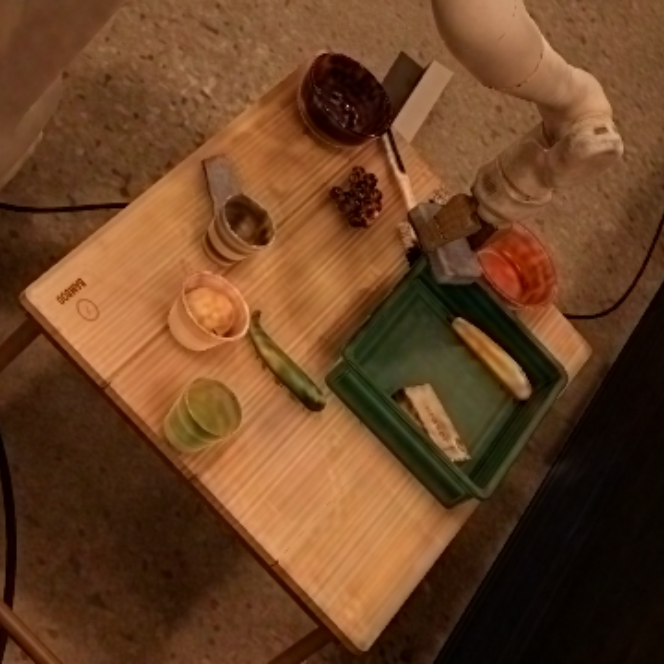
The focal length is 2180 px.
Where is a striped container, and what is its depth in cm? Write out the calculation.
Position in the image: (253, 231)
Edges: (221, 265), (259, 204)
Size in pixels = √((259 - 221)² + (265 - 204)²) = 72 px
True size ≈ 9.2 cm
Depth = focal length · true size / size in pixels = 2180 · 9.2 / 72 = 278.6 cm
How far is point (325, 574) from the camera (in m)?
2.616
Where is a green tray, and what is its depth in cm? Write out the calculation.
Position in the image: (384, 366)
Edges: (376, 307), (520, 451)
Size in pixels = √((520 - 376)² + (451 - 307)²) = 204 px
True size ≈ 26.9 cm
Depth = focal length · true size / size in pixels = 2180 · 26.9 / 204 = 287.5 cm
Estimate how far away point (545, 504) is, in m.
3.583
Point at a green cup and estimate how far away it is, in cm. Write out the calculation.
Position in the image: (203, 395)
Edges: (174, 446), (230, 390)
Size in pixels = √((230 - 174)² + (446 - 390)²) = 79 px
True size ≈ 9.2 cm
Depth = focal length · true size / size in pixels = 2180 · 9.2 / 79 = 253.9 cm
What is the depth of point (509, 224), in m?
2.776
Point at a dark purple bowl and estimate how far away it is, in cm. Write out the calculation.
Position in the image: (362, 113)
Edges: (308, 68), (377, 138)
Size in pixels = √((377 - 308)² + (138 - 68)²) = 98 px
True size ≈ 13.4 cm
Depth = focal length · true size / size in pixels = 2180 · 13.4 / 98 = 298.1 cm
